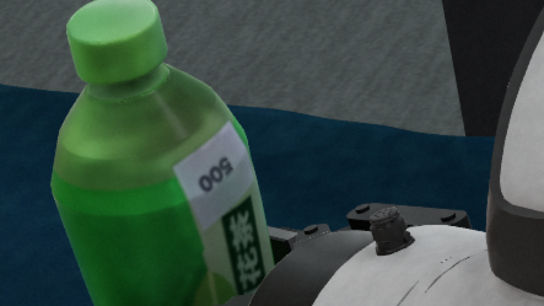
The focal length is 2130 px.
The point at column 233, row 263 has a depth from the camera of 0.705 metres.
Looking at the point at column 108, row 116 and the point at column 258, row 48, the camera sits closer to the point at column 108, row 116.
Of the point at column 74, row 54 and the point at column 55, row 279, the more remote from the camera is the point at column 55, row 279.
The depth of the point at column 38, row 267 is 0.996 metres.
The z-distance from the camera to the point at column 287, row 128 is 1.050 metres.
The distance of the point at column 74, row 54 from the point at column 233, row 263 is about 0.089 metres.
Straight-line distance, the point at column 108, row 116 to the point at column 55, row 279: 0.316 metres.
